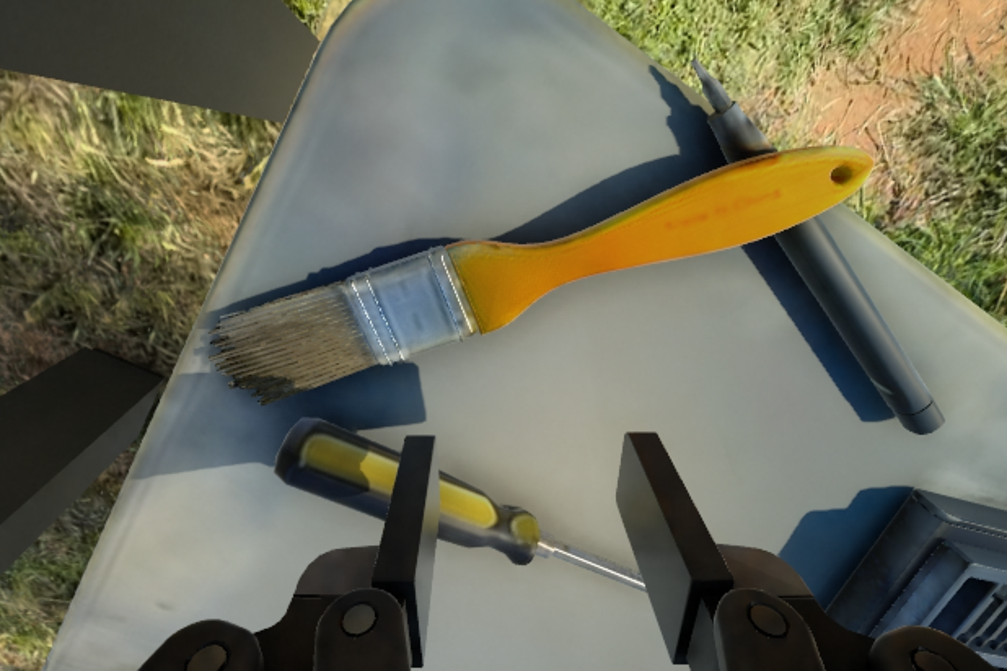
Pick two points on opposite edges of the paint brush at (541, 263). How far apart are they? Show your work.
Actual span ≈ 17.8 cm
Edge pixels: (216, 370), (869, 156)
Apparent span = √((869 − 216)² + (370 − 156)²) = 687 px
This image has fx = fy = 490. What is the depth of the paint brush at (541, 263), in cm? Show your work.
Depth = focal length × actual span ÷ apparent span = 490 × 17.8 ÷ 687 = 12.7 cm
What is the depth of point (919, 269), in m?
0.154
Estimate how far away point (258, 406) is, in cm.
15.0
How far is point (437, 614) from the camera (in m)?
0.186
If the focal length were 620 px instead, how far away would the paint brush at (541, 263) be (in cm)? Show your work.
Depth = focal length × actual span ÷ apparent span = 620 × 17.8 ÷ 687 = 16.1 cm
